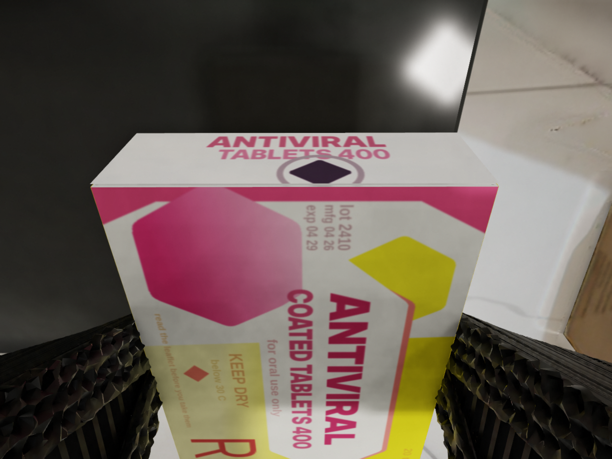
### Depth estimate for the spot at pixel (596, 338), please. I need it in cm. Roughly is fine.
about 69 cm

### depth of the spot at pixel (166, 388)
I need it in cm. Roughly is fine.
about 10 cm

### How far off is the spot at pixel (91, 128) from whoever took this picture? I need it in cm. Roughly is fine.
about 14 cm

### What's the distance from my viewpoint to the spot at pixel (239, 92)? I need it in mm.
about 132 mm

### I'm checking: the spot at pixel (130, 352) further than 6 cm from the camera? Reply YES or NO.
YES

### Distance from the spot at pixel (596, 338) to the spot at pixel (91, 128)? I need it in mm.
about 809 mm

